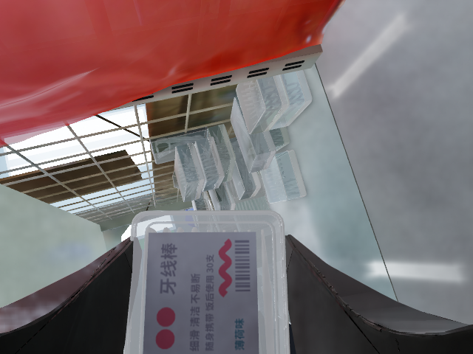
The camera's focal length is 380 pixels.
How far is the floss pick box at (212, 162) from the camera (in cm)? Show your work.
True size ≈ 2.6 cm
Opposite edges: (201, 165), (220, 161)
Size in the image = √((220 - 201)² + (165 - 161)²) = 19 px
Depth = focal length × true size / size in the image = 380 × 2.6 / 19 = 52.0 cm
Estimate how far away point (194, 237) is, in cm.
13.8
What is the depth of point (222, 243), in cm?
13.8
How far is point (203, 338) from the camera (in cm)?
13.0
